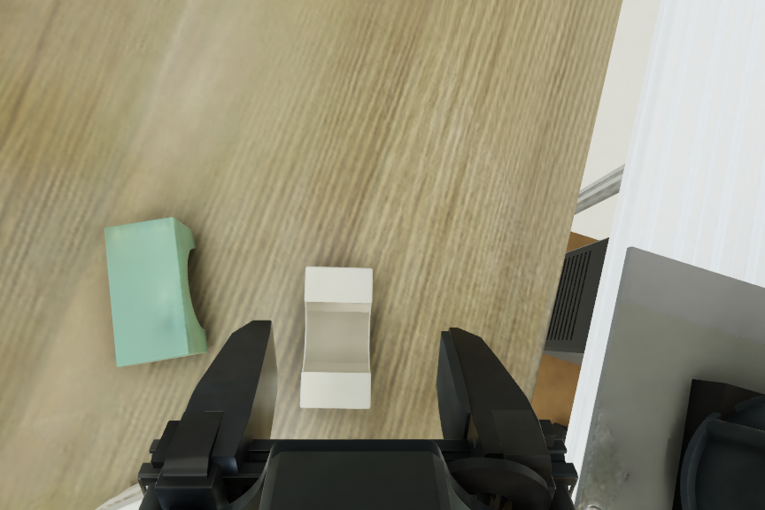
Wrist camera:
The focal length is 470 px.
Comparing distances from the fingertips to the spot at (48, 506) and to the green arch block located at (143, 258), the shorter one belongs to the green arch block located at (143, 258).
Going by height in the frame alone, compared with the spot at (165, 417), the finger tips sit higher.
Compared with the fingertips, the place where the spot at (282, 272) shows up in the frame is higher.
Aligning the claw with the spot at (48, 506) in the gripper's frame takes 0.14 metres left and 0.10 metres down.
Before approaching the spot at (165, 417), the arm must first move 0.09 metres left and 0.08 metres down.
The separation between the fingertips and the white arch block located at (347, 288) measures 0.06 metres.
